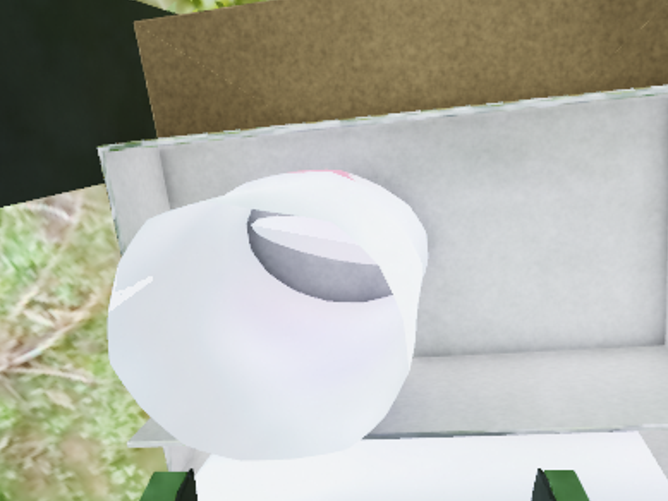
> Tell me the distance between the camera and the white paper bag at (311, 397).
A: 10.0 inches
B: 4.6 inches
A
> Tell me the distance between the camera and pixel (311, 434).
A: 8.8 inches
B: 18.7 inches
A
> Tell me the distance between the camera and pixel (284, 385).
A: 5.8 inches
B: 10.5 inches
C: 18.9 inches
B
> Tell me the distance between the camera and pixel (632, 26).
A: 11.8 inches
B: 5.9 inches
A
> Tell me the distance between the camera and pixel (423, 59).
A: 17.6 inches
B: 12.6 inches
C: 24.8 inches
B
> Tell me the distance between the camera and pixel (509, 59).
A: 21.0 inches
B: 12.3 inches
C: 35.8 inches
B
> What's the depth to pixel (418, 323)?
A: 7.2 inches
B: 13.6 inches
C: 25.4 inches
B
